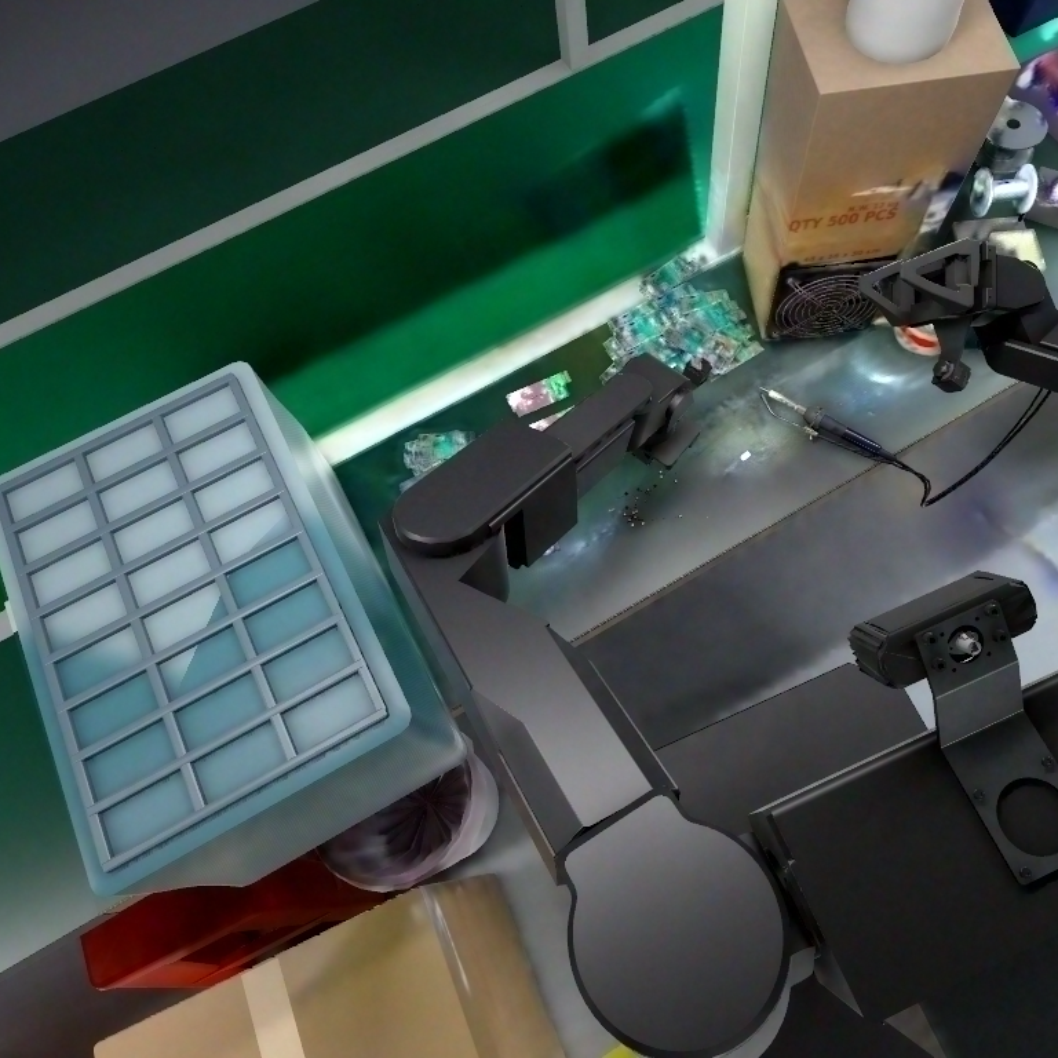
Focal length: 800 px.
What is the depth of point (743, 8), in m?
0.833
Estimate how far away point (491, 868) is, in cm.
152.7
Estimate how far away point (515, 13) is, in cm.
140.7
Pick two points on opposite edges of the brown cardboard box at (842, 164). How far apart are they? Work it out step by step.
Real size ≈ 23.6 cm
Opposite edges: (757, 152), (962, 181)
Size in the image = √((962 - 757)² + (181 - 152)²) = 207 px
